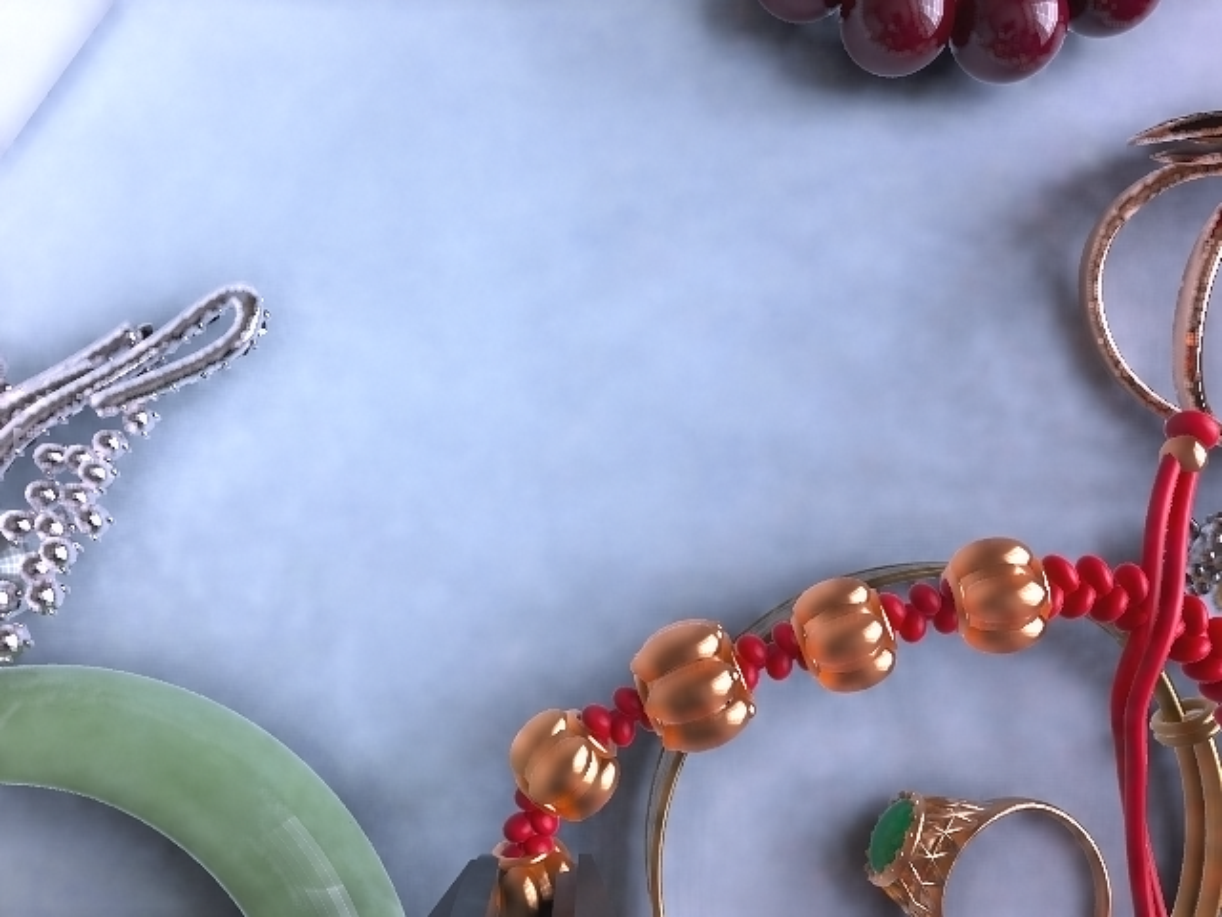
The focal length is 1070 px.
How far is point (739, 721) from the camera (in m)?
0.089
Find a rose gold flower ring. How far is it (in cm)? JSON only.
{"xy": [1182, 369], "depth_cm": 10.2}
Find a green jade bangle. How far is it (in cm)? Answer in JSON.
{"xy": [228, 805], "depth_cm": 10.3}
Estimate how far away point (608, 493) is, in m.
0.122
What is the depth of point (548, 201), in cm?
12.5
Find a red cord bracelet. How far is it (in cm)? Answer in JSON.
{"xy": [970, 604], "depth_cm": 8.5}
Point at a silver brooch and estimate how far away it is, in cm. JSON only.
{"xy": [50, 400], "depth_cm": 11.5}
